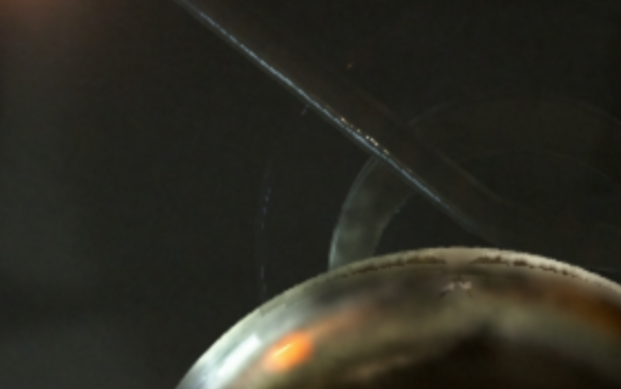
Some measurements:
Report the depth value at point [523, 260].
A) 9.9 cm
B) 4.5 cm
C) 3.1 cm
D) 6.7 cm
A) 9.9 cm
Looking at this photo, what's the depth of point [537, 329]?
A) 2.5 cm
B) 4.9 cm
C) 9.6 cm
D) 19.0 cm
C) 9.6 cm
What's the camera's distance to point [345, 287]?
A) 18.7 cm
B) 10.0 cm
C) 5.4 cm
B) 10.0 cm
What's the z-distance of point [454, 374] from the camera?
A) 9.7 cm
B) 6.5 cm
A) 9.7 cm
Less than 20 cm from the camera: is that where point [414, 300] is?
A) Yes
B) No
A) Yes
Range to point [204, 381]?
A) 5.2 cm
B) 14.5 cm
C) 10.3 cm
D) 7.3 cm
C) 10.3 cm
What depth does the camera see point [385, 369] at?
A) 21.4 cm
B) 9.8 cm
B) 9.8 cm
